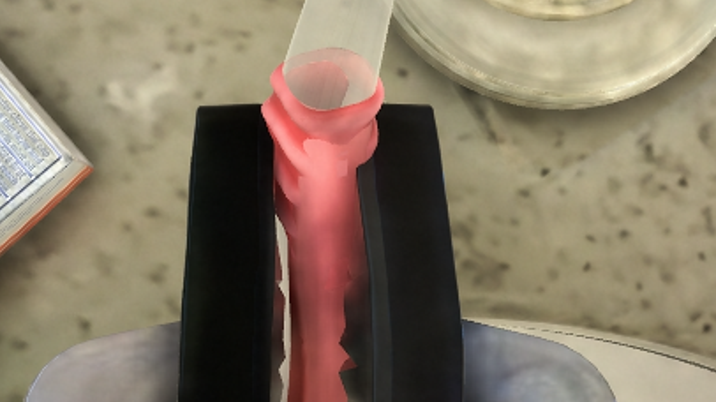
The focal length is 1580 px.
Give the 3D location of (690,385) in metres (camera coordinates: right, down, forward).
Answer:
(0.084, 0.046, 0.406)

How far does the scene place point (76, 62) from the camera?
1.177ft

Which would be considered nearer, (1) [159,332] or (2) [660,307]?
(1) [159,332]

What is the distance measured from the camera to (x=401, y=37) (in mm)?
365

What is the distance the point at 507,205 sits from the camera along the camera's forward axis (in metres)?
0.36

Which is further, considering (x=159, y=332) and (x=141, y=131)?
(x=141, y=131)

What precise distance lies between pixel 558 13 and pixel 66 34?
0.368 feet

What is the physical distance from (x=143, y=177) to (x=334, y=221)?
0.22 metres

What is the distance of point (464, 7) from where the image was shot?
359mm

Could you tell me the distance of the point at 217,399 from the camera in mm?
116

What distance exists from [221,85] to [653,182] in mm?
101

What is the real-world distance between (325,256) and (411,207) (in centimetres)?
1.1

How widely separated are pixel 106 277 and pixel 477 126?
0.297ft

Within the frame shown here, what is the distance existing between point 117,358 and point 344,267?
2.6 centimetres

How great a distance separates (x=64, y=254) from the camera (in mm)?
350

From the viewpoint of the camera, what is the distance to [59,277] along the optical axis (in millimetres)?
349

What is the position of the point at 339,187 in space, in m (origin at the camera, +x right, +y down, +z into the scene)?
(-0.002, -0.001, 0.135)

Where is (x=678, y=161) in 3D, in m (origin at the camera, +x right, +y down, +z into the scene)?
(0.073, -0.009, 0.364)

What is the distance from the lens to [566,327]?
1.185 ft

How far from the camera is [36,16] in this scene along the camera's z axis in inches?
14.17
